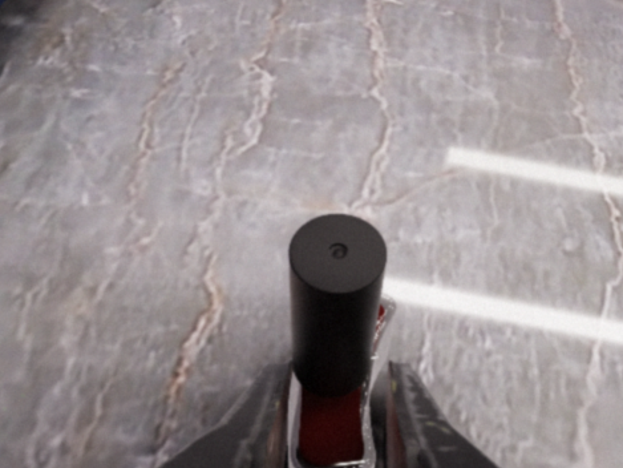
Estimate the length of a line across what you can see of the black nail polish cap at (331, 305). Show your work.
Actual size ≈ 1.4 cm
Opposite edges: (291, 305), (379, 305)
Size in the image = 379 − 291 = 88 px
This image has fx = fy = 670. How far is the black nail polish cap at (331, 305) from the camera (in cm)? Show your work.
Depth = focal length × actual size / size in the image = 670 × 1.4 / 88 = 10.7 cm
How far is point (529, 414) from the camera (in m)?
0.154
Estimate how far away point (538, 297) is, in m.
0.175
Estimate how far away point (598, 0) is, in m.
0.267
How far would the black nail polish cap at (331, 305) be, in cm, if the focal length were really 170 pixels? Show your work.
Depth = focal length × actual size / size in the image = 170 × 1.4 / 88 = 2.7 cm
